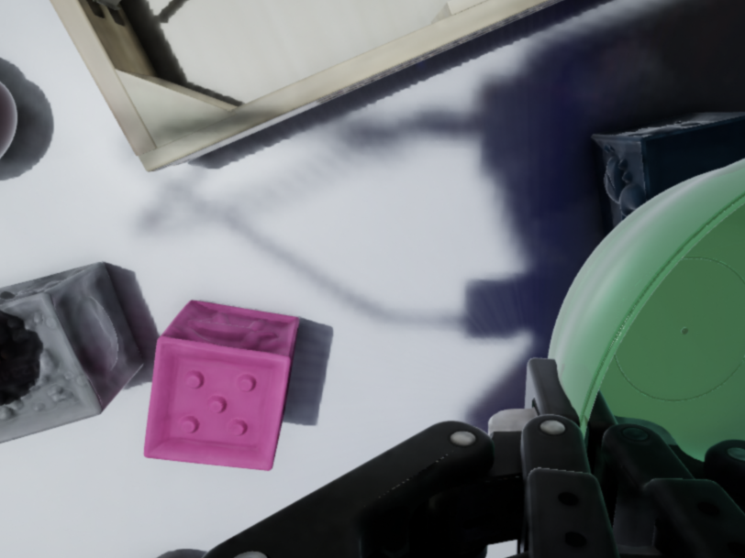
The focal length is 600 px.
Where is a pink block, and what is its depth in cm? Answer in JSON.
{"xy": [219, 401], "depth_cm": 25.2}
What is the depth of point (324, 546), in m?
0.09
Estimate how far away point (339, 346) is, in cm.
30.9
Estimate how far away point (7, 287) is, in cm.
27.8
